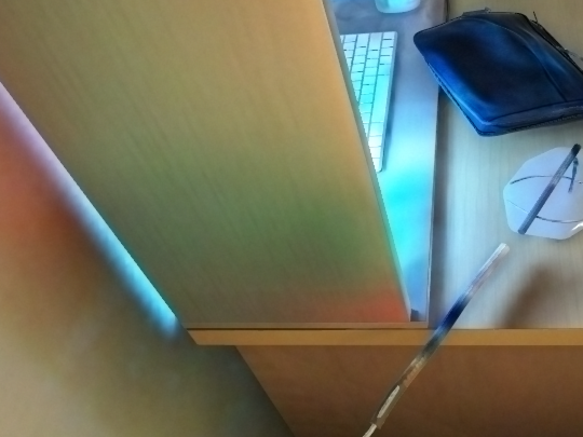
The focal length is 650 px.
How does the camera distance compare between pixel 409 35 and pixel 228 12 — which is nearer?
pixel 228 12

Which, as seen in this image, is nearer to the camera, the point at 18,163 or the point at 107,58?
the point at 107,58

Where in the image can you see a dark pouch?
(501,57)

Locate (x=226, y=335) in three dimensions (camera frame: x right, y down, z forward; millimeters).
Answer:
(-67, 120, 680)

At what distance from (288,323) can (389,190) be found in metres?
0.19

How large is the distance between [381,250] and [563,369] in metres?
0.29

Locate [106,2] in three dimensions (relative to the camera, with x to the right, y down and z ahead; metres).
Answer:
(-0.110, -0.128, 0.399)

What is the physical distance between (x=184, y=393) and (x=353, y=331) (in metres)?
0.21

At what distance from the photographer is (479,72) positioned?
2.436 feet

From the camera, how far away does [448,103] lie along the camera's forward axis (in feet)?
2.66

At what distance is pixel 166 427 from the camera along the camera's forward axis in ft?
2.22

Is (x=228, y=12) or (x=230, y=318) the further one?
(x=230, y=318)

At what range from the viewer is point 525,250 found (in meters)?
0.63

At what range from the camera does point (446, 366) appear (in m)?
0.71

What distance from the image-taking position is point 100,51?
0.43m

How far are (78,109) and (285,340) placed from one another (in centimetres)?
31.4

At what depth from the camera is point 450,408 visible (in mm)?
782

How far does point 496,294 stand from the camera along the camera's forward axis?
0.61 metres
